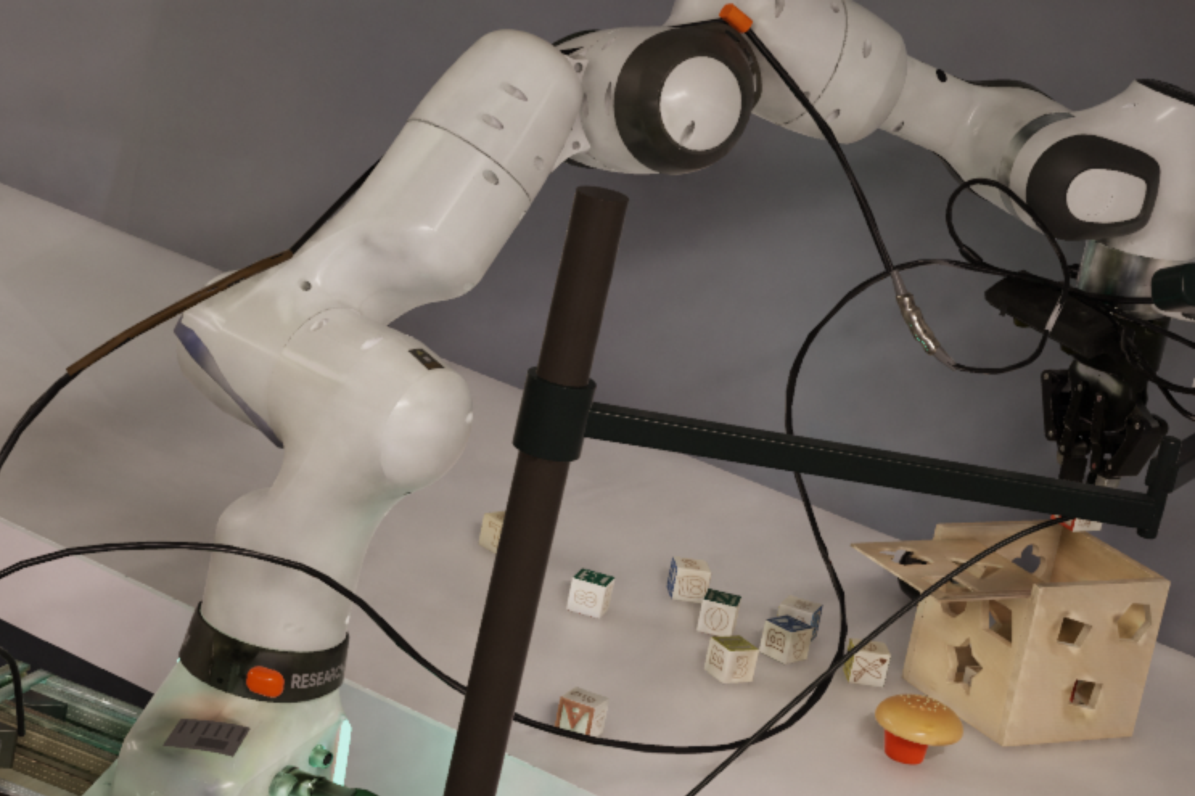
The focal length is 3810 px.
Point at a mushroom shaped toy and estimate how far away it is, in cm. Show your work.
Location: (904, 722)
Opposite edges: (878, 705), (963, 733)
Size in pixels = √((963 - 878)² + (733 - 705)²) = 89 px
Real size ≈ 7.0 cm
Distance from the camera = focal length × real size / size in pixels = 3810 × 7.0 / 89 = 299.7 cm
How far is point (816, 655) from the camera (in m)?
3.239
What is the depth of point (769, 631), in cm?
321.0
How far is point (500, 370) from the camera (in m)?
3.822
